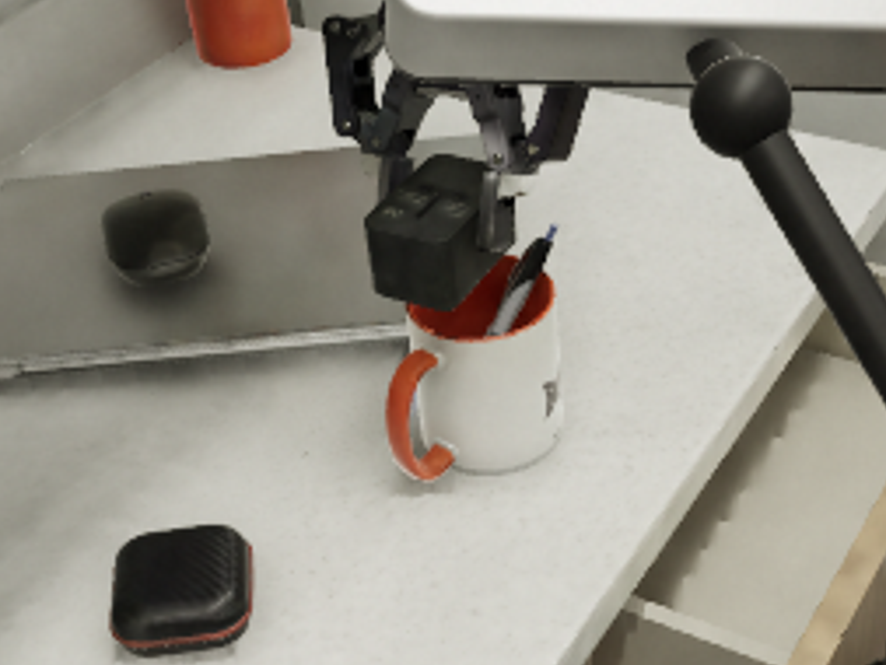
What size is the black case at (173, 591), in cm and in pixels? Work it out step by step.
Actual size ~ 7.1 cm
Edges: (112, 591), (254, 591)
Apparent size = 254 - 112 = 142 px
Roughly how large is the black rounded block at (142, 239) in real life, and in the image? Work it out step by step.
Actual size ~ 6.7 cm
Edges: (105, 249), (205, 224)
Apparent size = sqrt((205 - 105)**2 + (249 - 224)**2) = 103 px
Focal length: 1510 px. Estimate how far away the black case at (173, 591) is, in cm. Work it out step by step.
Depth = focal length * actual size / apparent size = 1510 * 7.1 / 142 = 75.5 cm
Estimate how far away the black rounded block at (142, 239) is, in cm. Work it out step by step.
Depth = focal length * actual size / apparent size = 1510 * 6.7 / 103 = 98.2 cm
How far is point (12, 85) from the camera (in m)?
1.156
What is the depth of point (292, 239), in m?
1.015
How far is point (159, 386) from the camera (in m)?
0.938
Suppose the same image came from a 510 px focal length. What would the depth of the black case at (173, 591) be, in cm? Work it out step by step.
Depth = focal length * actual size / apparent size = 510 * 7.1 / 142 = 25.5 cm
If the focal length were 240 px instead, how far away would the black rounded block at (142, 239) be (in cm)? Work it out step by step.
Depth = focal length * actual size / apparent size = 240 * 6.7 / 103 = 15.6 cm
